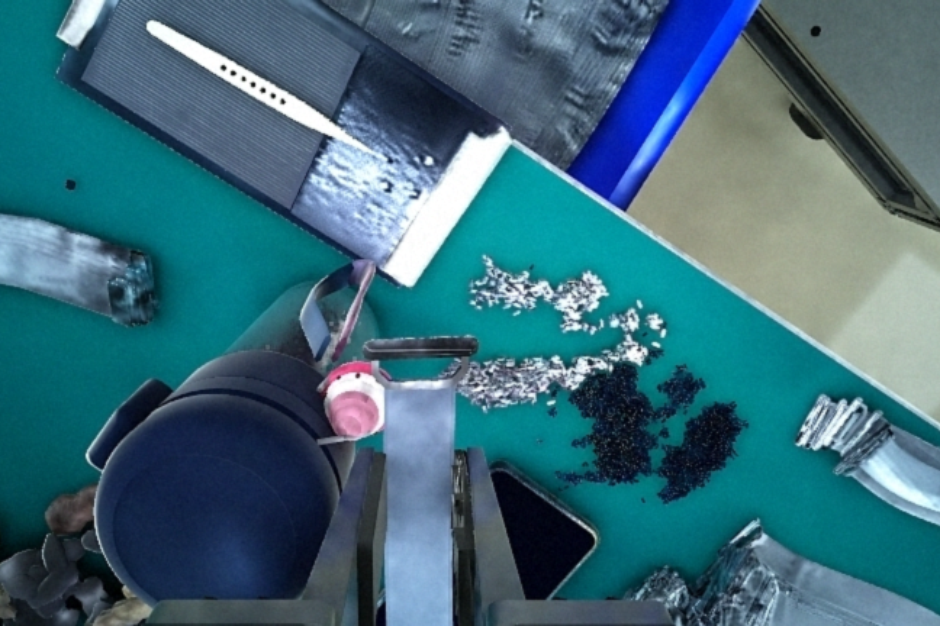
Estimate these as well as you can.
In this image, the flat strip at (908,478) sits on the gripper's right.
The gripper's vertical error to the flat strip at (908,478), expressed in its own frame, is 10.5 centimeters down.
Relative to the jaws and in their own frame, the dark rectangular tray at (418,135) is 0.6 centimeters left, 8.1 centimeters up and 25.3 centimeters forward.
